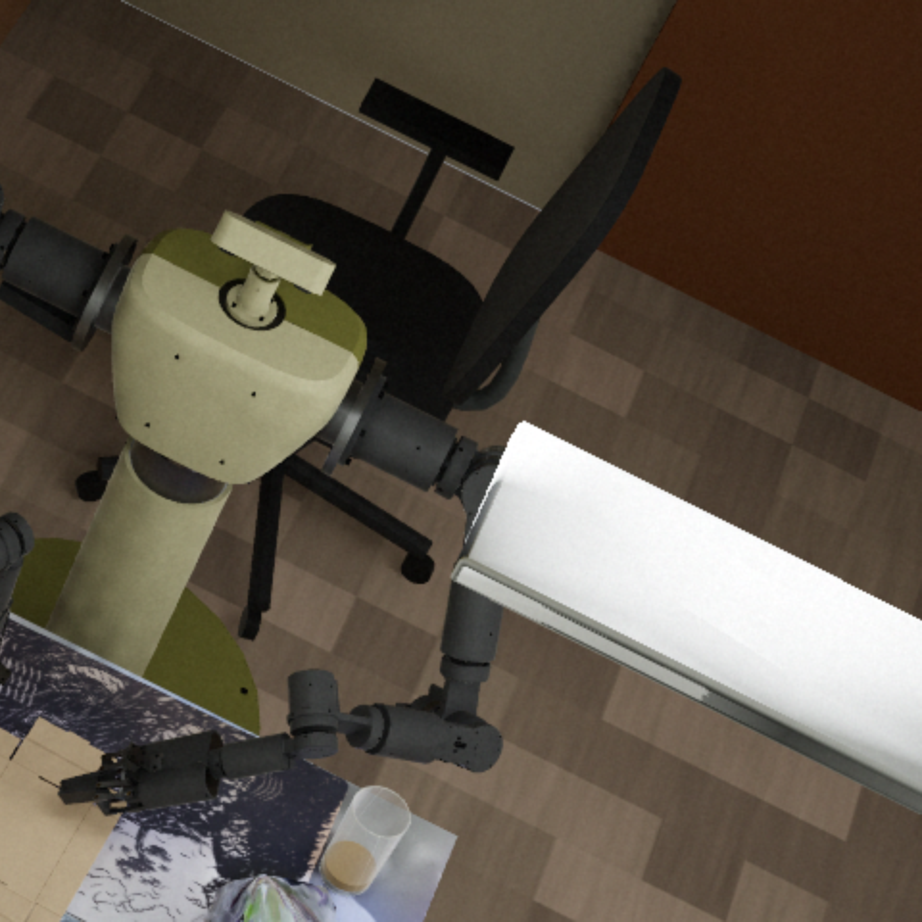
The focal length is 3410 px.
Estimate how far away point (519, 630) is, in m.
5.958
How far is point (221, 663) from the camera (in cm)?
521.8
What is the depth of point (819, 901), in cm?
577.9
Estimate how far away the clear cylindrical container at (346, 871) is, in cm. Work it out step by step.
Physical size ≈ 16.2 cm
Opposite edges: (338, 894), (391, 791)
Size in the image = sqrt((391 - 338)^2 + (894 - 791)^2) = 116 px
Distance = focal length * physical size / size in the image = 3410 * 16.2 / 116 = 476.2 cm
